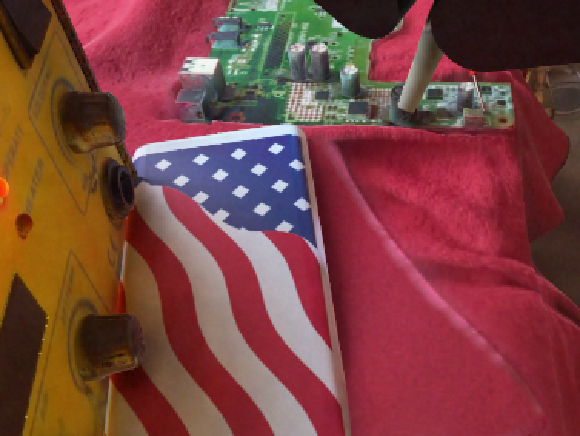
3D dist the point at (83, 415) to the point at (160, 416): 0.021 meters
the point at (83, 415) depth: 0.188 meters
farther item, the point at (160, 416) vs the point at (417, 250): the point at (417, 250)
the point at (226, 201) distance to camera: 0.244 meters
